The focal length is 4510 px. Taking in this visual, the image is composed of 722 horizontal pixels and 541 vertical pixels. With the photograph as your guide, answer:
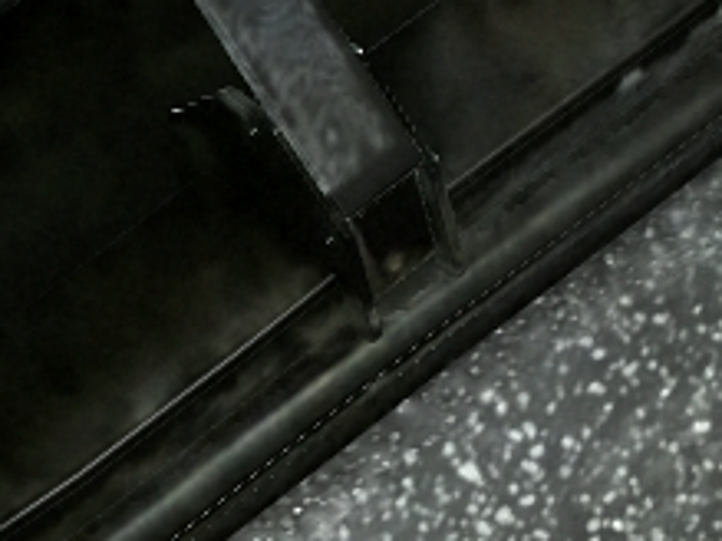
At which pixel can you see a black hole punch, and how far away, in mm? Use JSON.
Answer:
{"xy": [47, 420], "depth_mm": 815}

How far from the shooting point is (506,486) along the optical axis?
827mm

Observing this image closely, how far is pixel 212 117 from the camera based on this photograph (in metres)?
0.831

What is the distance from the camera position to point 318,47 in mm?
812

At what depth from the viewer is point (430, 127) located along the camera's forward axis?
848mm

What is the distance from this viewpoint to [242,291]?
82.8cm

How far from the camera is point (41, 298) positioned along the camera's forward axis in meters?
0.835

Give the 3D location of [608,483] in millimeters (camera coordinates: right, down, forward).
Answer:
(45, 39, 824)

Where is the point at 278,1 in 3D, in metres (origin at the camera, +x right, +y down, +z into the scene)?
(-0.015, -0.048, 0.810)

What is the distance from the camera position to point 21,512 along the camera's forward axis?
0.803 meters

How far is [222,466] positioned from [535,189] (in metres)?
0.084

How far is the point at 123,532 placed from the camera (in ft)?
2.674
